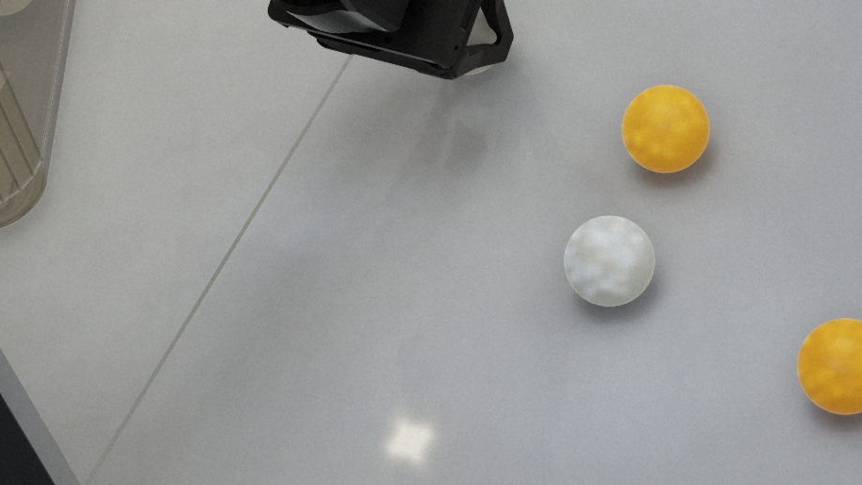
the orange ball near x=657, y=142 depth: 1.4 m
